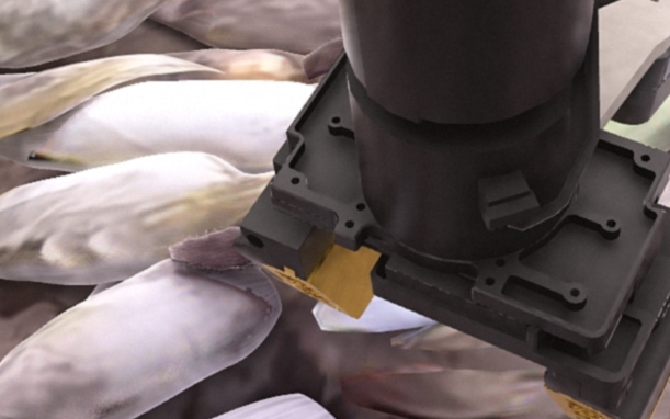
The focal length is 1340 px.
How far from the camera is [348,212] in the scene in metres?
0.352

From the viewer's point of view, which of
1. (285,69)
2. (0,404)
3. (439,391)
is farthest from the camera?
(285,69)

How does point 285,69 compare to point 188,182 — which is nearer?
point 188,182

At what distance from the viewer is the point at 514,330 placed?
341mm

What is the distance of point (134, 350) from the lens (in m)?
0.557

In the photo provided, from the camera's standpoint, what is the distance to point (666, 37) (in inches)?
14.71

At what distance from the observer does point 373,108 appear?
314mm

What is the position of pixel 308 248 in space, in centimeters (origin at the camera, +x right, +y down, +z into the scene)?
(-0.8, 1.1, 38.3)

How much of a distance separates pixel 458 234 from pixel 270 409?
277 millimetres

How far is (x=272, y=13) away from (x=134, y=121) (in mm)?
143

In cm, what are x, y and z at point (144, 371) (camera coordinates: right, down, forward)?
(-8.0, 6.8, 55.8)

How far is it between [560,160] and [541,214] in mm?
16

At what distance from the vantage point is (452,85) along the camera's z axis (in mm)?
285

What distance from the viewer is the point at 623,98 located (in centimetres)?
36.5

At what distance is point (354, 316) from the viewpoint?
0.441 metres

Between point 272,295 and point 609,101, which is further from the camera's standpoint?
point 272,295

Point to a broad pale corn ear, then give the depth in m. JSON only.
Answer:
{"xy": [222, 320], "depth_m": 0.586}

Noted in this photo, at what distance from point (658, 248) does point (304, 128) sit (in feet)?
0.331
